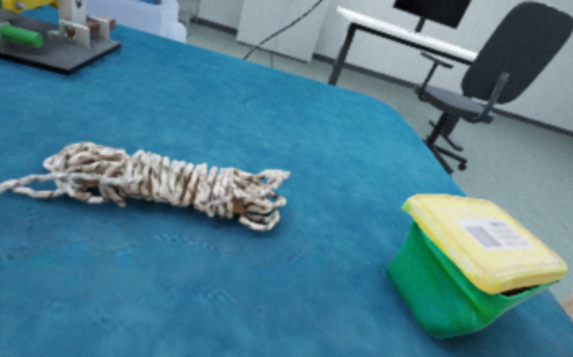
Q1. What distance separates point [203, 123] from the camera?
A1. About 399 mm.

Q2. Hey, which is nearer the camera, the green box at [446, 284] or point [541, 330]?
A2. The green box at [446, 284].

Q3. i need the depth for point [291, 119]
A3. About 486 mm.

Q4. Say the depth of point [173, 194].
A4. About 251 mm.

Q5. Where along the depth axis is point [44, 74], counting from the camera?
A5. About 388 mm.

